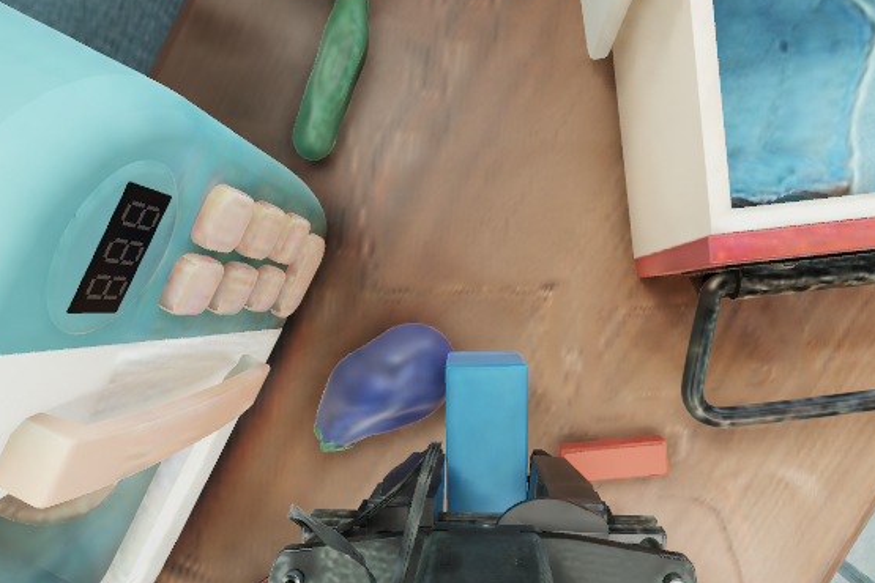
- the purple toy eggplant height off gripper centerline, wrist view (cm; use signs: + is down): -2.6
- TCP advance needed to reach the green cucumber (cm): 4.2
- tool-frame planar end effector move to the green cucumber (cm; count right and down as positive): [-7.0, -15.8]
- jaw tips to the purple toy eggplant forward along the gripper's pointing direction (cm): 1.7
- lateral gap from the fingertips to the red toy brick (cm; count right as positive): +5.2
